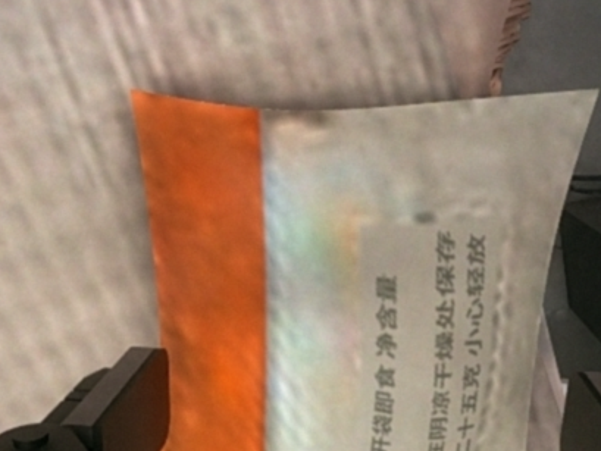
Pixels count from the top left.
The camera sees the spot at pixel 542,147 at a depth of 14.6 cm.
The distance from the camera to the spot at pixel 271,228 comes out to 14.7 cm.
The range from the camera to the spot at pixel 268,209 is 14.7 cm.
